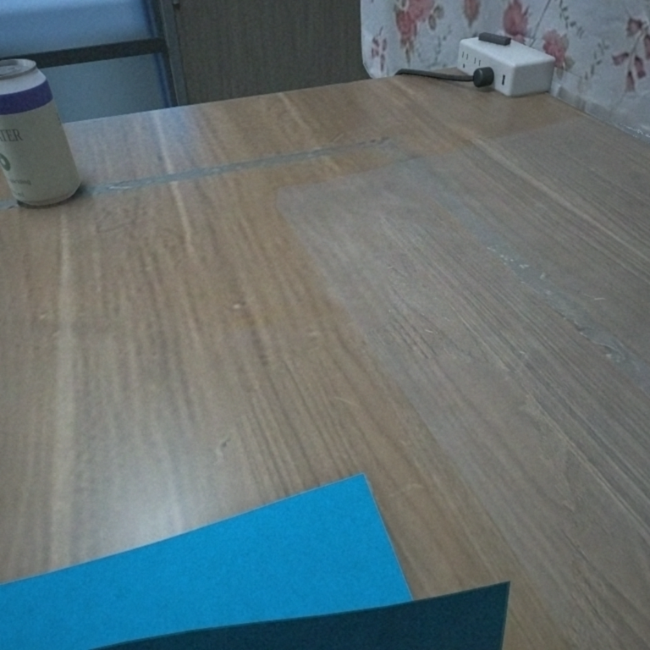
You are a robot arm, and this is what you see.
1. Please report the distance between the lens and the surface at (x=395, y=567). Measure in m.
Roughly 0.266m from the viewpoint.
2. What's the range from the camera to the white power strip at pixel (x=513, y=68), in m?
The white power strip at pixel (x=513, y=68) sits about 0.738m away.
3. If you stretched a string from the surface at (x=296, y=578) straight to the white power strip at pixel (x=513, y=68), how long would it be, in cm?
It's about 69.6cm.
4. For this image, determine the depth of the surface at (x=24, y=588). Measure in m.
It's roughly 0.272m from the lens.
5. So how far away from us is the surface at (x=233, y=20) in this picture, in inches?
Maybe 70.5in.
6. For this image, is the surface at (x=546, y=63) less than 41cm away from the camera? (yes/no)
no
